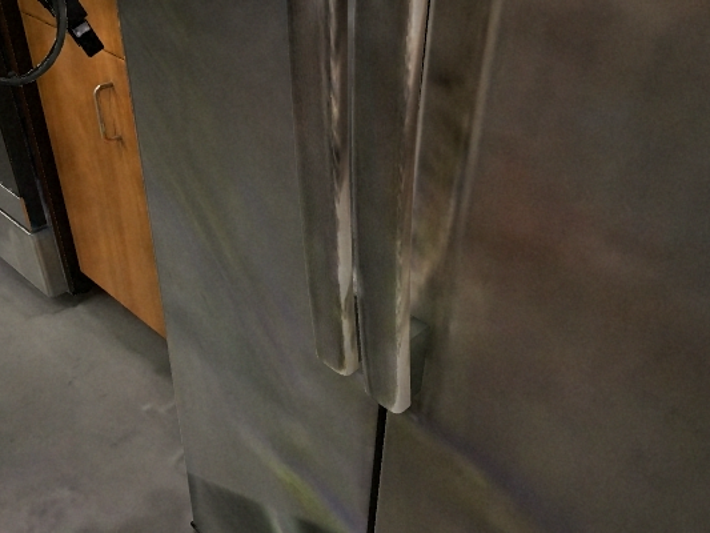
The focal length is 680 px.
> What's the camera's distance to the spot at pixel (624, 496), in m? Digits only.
0.41
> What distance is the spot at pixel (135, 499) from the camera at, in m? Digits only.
1.23
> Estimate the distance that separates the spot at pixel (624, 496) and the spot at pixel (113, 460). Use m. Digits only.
1.10
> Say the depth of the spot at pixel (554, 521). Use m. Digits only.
0.46
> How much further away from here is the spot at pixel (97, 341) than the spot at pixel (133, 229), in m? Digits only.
0.24
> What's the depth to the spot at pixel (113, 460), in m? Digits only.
1.29
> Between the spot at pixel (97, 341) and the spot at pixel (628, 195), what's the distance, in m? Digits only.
1.43
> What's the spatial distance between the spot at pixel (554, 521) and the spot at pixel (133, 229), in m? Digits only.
1.05
